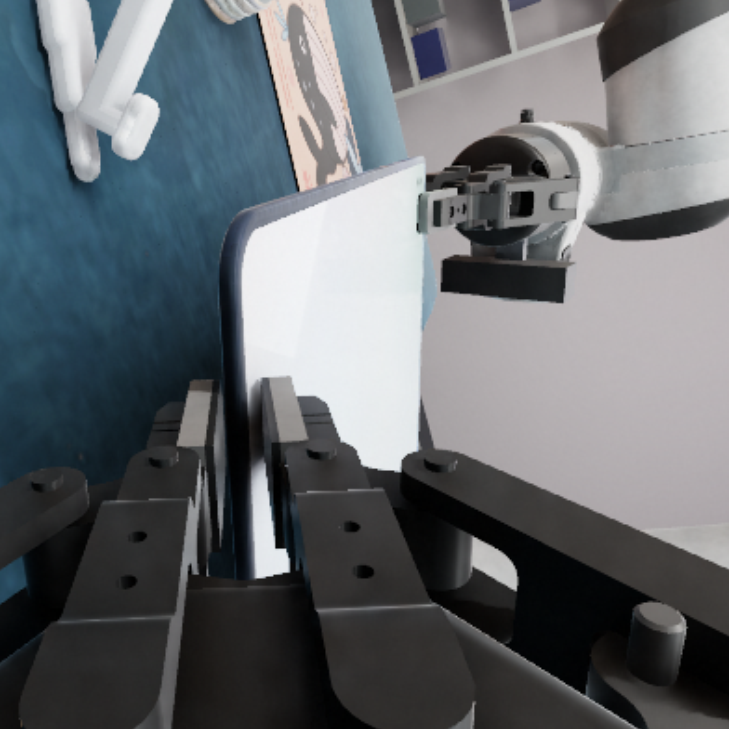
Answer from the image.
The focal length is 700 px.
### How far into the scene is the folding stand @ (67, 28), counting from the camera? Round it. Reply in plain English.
Close to 21 cm.

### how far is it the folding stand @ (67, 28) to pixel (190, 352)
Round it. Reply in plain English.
About 13 cm apart.

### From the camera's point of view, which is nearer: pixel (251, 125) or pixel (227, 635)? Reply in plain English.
Looks like pixel (227, 635).

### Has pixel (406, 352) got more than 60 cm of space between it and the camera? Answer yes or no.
no

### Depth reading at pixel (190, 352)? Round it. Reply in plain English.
That's 28 cm.

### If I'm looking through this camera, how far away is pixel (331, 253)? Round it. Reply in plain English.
21 cm, roughly.

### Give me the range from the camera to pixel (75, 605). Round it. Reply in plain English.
Somewhere near 7 cm.

